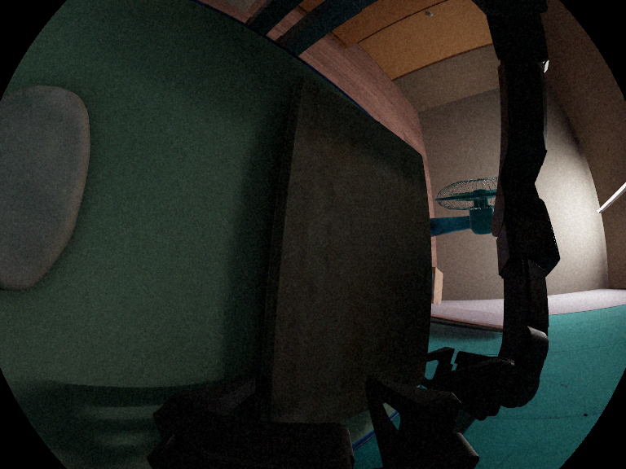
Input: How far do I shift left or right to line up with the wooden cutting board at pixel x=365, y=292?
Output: Right by 4.2 centimeters.
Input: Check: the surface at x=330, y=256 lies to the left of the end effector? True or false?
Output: False.
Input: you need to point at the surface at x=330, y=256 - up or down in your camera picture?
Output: Up.
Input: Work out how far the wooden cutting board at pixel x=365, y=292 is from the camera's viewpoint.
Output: Approximately 18.2 centimeters.
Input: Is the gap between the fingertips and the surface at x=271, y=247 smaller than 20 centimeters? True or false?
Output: True.
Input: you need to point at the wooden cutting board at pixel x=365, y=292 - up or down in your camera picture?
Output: Up.
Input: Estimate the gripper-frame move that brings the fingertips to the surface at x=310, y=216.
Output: Left by 0.2 centimeters, up by 11.3 centimeters, forward by 2.5 centimeters.
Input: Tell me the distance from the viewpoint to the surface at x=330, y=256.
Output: Approximately 16.7 centimeters.
